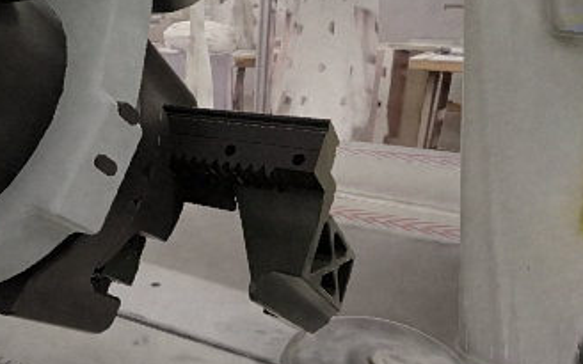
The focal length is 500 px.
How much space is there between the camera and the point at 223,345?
0.201m

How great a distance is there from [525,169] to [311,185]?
0.118 m

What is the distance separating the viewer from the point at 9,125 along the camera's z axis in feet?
0.217

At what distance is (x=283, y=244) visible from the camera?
98 mm

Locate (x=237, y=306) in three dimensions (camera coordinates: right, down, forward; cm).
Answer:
(-2.6, 5.9, 23.1)

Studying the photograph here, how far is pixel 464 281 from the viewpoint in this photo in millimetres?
209

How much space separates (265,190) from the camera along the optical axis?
10.1 cm

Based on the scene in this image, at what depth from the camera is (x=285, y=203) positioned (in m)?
0.100

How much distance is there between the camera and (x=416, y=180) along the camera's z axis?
1.510ft

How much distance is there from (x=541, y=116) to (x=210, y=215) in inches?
8.39

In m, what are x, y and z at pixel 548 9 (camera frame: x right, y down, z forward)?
(0.076, -0.051, 0.175)

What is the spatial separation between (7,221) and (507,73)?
0.547ft

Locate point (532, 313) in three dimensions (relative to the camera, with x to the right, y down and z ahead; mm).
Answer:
(86, 49, 197)

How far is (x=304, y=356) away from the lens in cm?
17.5

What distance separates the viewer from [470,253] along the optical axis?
0.204m
